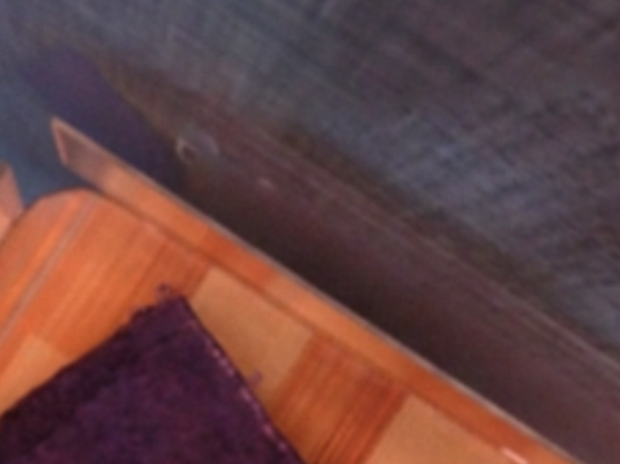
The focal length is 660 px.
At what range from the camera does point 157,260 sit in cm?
16.5

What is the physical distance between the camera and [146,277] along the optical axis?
0.163m

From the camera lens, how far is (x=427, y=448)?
175mm

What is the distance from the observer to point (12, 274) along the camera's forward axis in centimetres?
15.4

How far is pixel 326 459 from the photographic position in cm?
16.7

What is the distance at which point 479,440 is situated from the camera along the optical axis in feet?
0.588

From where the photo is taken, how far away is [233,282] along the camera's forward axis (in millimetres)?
169
